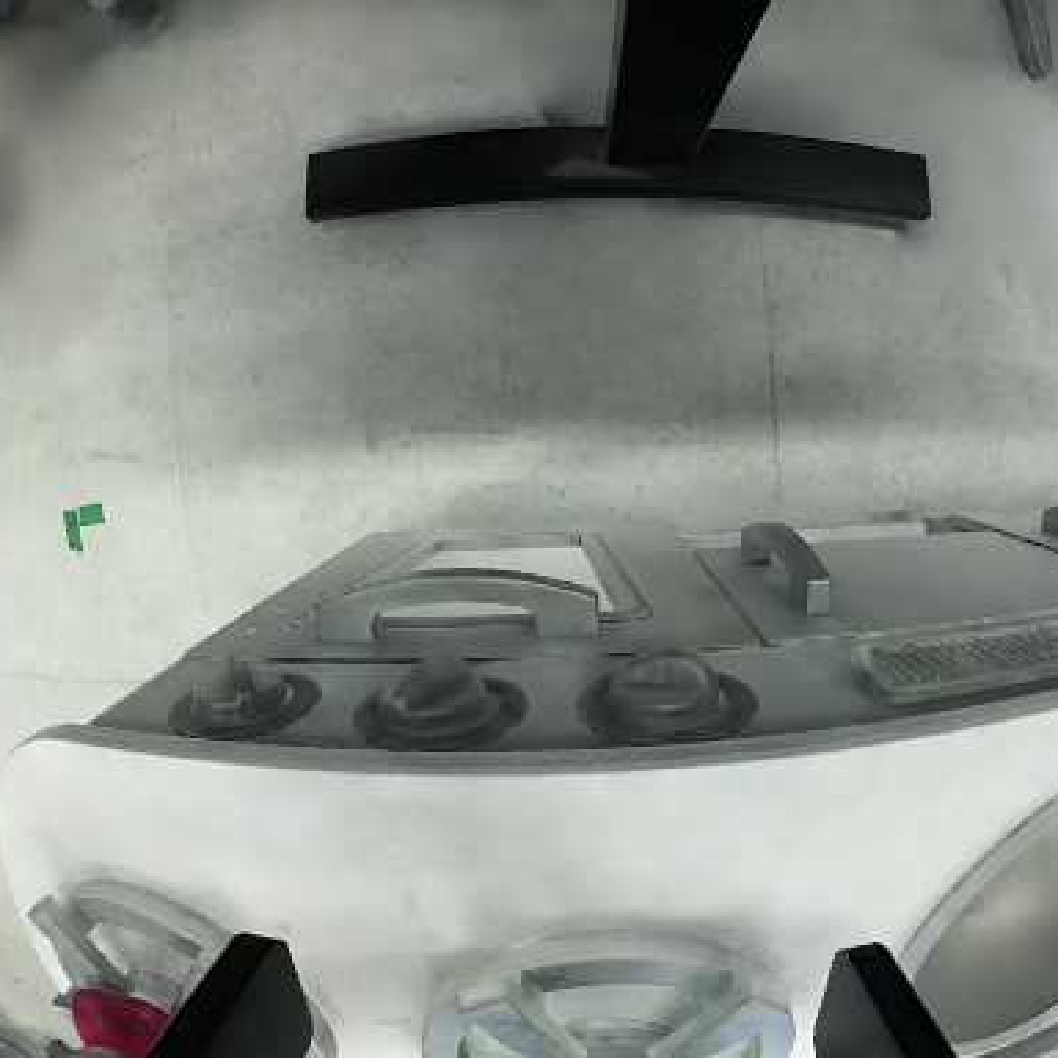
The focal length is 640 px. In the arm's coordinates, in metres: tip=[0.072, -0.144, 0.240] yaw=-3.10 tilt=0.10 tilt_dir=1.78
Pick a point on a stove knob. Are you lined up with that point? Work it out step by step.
Stove knob: pixel (433, 692)
Spot straight below the gripper: (567, 599)
Gap right in the image ≈ -0.042 m
Gap up in the image ≈ -0.010 m
Image right, in the arm's axes = (cos(yaw), sin(yaw)) = (cos(-3.10), sin(-3.10)) = (-0.999, -0.042)
Image up, in the arm's axes = (-sin(yaw), cos(yaw)) = (0.042, -0.999)
Move = gap right * image right + gap up * image up = -0.042 * (-0.999, -0.042) + (-0.010) * (0.042, -0.999) = (0.042, 0.012) m
New position = tip + move = (0.072, -0.144) + (0.042, 0.012) = (0.114, -0.132) m
Length of the move = sqrt(0.042^2 + 0.012^2) = 0.044 m
Lined up (within 0.02 m)? 0.044 >= 0.02, so no
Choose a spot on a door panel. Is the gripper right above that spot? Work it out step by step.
Door panel: pixel (596, 579)
Spot straight below the gripper: (567, 599)
Gap right in the image ≈ 0.016 m
Gap up in the image ≈ -0.024 m (measured in the arm's xy plane; from this camera angle, the point appears above the landing spot)
Image right, in the arm's axes = (cos(yaw), sin(yaw)) = (cos(-3.10), sin(-3.10)) = (-0.999, -0.042)
Image up, in the arm's axes = (-sin(yaw), cos(yaw)) = (0.042, -0.999)
Move = gap right * image right + gap up * image up = 0.016 * (-0.999, -0.042) + (-0.024) * (0.042, -0.999) = (-0.017, 0.023) m
New position = tip + move = (0.072, -0.144) + (-0.017, 0.023) = (0.055, -0.121) m
Length of the move = sqrt((-0.017)^2 + 0.023^2) = 0.029 m
Lined up (within 0.02 m)? 0.029 >= 0.02, so no
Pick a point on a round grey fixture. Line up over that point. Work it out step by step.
Round grey fixture: pixel (1023, 891)
Spot straight below the gripper: (567, 599)
Gap right in the image ≈ 0.225 m
Gap up in the image ≈ -0.143 m
Image right, in the arm's axes = (cos(yaw), sin(yaw)) = (cos(-3.10), sin(-3.10)) = (-0.999, -0.042)
Image up, in the arm's axes = (-sin(yaw), cos(yaw)) = (0.042, -0.999)
Move = gap right * image right + gap up * image up = 0.225 * (-0.999, -0.042) + (-0.143) * (0.042, -0.999) = (-0.231, 0.133) m
New position = tip + move = (0.072, -0.144) + (-0.231, 0.133) = (-0.159, -0.011) m
Length of the move = sqrt((-0.231)^2 + 0.133^2) = 0.267 m
Lined up before moving (within 0.02 m)? 0.267 >= 0.02, so no
